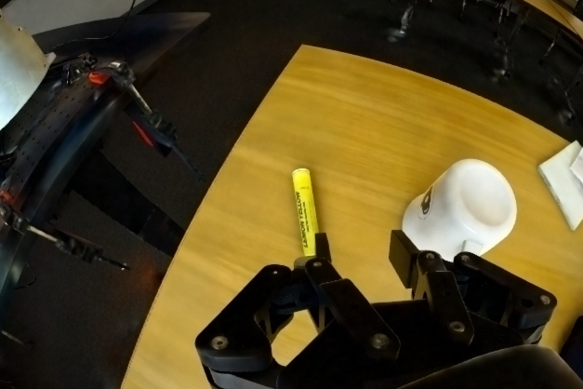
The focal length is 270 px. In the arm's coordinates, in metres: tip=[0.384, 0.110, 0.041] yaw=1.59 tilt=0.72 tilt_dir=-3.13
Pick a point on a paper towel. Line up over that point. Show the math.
Paper towel: at (568, 183)
Where the gripper would land: (340, 270)
Error right in the picture ≈ 0.392 m
Error up in the picture ≈ 0.083 m
Picture right, in the arm's axes = (cos(yaw), sin(yaw)) = (cos(1.59), sin(1.59)) = (-0.019, 1.000)
Picture up, in the arm's axes = (-sin(yaw), cos(yaw)) = (-1.000, -0.019)
Move = error right × picture right + error up × picture up = 0.392 × (-0.019, 1.000) + 0.083 × (-1.000, -0.019) = (-0.090, 0.390) m
Target = tip + move = (0.384, 0.110) + (-0.090, 0.390) = (0.294, 0.500) m
Length of the move = √((-0.090)² + 0.390²) = 0.400 m
Lined up already (within 0.02 m)? 0.400 ≥ 0.02, so no
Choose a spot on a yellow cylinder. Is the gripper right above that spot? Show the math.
Yellow cylinder: at (308, 216)
Where the gripper would land: (340, 270)
Error right in the picture ≈ -0.029 m
Error up in the picture ≈ 0.051 m
Picture right, in the arm's axes = (cos(yaw), sin(yaw)) = (cos(1.59), sin(1.59)) = (-0.019, 1.000)
Picture up, in the arm's axes = (-sin(yaw), cos(yaw)) = (-1.000, -0.019)
Move = error right × picture right + error up × picture up = -0.029 × (-0.019, 1.000) + 0.051 × (-1.000, -0.019) = (-0.050, -0.030) m
Target = tip + move = (0.384, 0.110) + (-0.050, -0.030) = (0.334, 0.080) m
Length of the move = √((-0.050)² + (-0.030)²) = 0.058 m
Lined up (within 0.02 m)? 0.058 ≥ 0.02, so no
